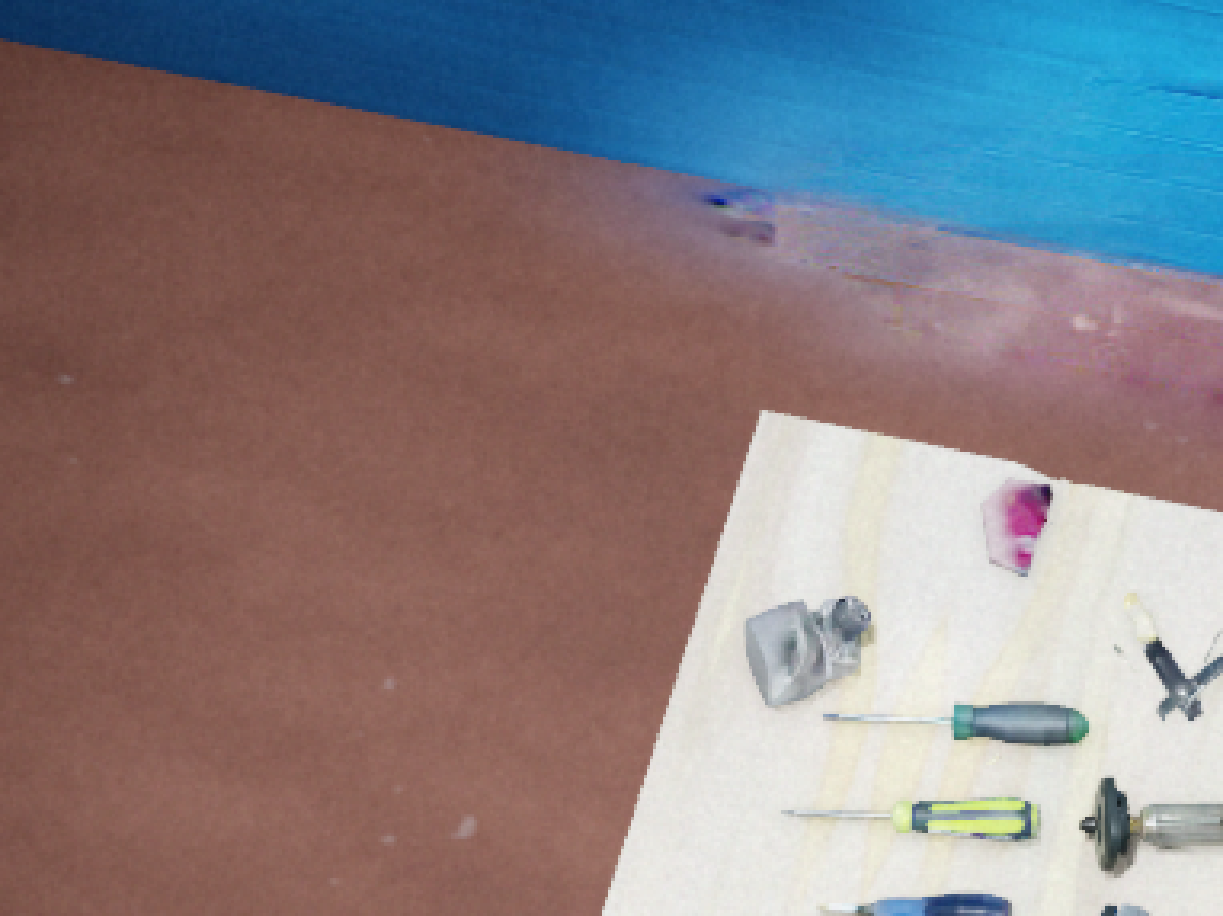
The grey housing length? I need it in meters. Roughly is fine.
0.1 m
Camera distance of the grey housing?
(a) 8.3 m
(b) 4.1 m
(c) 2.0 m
b
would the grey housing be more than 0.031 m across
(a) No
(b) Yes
b
